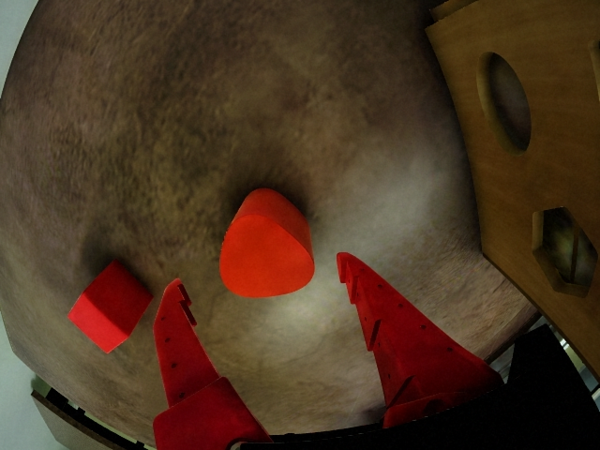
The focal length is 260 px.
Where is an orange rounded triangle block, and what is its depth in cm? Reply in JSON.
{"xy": [279, 239], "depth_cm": 9.3}
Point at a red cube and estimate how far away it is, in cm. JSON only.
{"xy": [119, 310], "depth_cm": 11.7}
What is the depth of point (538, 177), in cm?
6.6
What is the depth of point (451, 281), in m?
0.15
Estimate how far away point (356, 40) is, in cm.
9.4
